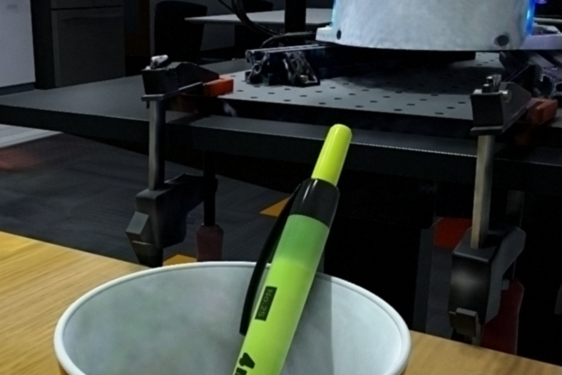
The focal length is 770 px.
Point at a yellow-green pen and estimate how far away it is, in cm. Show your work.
Pixel: (298, 243)
Edge pixels: (257, 260), (312, 278)
Size in the image = sqrt((312 - 257)^2 + (278 - 260)^2) = 58 px
True size ≈ 1.8 cm
Depth = focal length * true size / size in the image = 770 * 1.8 / 58 = 23.9 cm
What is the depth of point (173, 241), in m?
0.518
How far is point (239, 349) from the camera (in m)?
0.247
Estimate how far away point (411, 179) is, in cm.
48.9
